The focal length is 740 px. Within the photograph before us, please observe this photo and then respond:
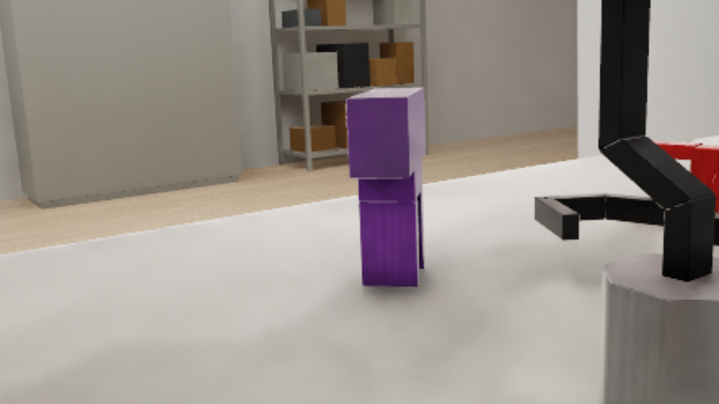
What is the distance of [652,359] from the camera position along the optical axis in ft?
0.307

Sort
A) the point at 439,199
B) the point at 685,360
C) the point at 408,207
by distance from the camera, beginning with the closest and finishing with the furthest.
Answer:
the point at 685,360
the point at 408,207
the point at 439,199

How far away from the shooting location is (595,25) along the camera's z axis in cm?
169.4

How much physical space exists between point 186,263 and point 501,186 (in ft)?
0.445

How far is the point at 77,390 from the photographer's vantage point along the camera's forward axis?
12.6 centimetres

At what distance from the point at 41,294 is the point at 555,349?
0.120 m

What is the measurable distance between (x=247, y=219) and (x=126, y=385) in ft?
0.410

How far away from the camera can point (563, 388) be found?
118 mm

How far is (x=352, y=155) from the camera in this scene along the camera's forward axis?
0.157 metres

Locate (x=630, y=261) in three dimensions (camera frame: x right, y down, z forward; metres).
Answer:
(0.039, 0.009, 0.106)

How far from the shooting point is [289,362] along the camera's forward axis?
13.3 centimetres

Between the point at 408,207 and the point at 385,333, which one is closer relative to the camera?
the point at 385,333

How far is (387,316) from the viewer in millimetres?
154

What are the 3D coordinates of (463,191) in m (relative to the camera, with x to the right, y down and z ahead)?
(0.040, -0.004, 0.281)

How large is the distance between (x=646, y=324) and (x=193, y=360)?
80 mm

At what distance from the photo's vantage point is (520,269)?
7.13 inches

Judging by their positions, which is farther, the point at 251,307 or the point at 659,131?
the point at 659,131

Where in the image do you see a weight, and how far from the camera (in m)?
(670, 351), 0.091 m

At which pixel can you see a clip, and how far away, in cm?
(390, 232), 16.8 cm
